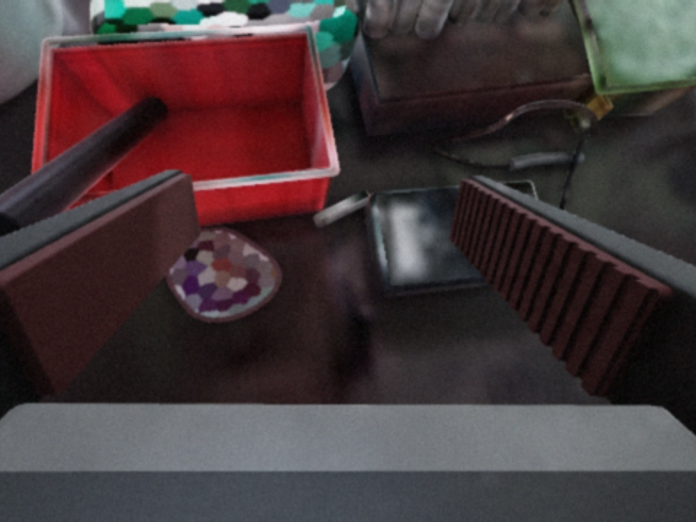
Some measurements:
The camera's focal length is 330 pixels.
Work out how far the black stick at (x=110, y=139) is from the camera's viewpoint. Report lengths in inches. Looks like 6.0 in.
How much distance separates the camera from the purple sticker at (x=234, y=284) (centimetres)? About 19.0 cm from the camera.
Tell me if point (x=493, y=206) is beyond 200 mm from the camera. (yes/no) No
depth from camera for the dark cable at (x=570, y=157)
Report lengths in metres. About 0.240 m.
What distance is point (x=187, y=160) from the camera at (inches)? 8.1 in.
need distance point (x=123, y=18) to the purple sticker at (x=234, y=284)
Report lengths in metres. Roughly 0.156 m.
